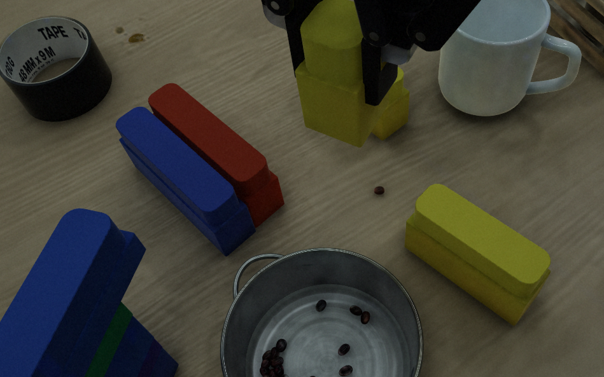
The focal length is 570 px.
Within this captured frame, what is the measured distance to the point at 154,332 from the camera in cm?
41.7

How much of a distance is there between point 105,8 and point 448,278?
46.2cm

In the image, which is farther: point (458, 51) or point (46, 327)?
point (458, 51)

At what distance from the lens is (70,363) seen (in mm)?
275

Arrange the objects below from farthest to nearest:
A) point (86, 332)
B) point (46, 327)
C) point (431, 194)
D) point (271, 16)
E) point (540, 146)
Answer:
point (540, 146) → point (431, 194) → point (86, 332) → point (46, 327) → point (271, 16)

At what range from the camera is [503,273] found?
0.35 meters

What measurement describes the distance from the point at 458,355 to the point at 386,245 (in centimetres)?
9.4

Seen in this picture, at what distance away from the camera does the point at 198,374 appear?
396 millimetres

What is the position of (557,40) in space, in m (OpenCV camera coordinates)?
(0.193, -0.112, 0.423)

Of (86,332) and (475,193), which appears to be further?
(475,193)

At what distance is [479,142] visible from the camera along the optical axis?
18.69 inches

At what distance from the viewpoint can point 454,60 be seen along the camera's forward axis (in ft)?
1.46

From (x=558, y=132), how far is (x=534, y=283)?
7.13 inches

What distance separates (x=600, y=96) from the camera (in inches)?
19.17

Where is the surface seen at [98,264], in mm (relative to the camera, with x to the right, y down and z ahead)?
(-99, 37, 285)

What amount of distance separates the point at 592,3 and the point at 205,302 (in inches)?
15.79

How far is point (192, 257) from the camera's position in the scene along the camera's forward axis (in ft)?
1.46
